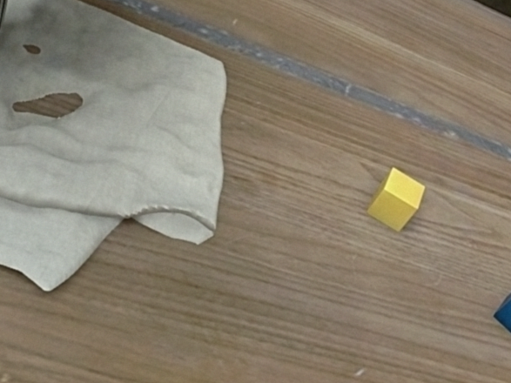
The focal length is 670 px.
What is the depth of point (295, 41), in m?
0.53
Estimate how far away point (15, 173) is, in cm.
32.1
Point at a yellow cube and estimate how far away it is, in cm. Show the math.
Pixel: (403, 201)
Opposite edges: (382, 222), (410, 177)
Apparent size = sqrt((410 - 382)^2 + (222 - 177)^2) = 53 px
Real size ≈ 3.4 cm
Depth = focal length * real size / apparent size = 670 * 3.4 / 53 = 43.0 cm
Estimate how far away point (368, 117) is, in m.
0.51
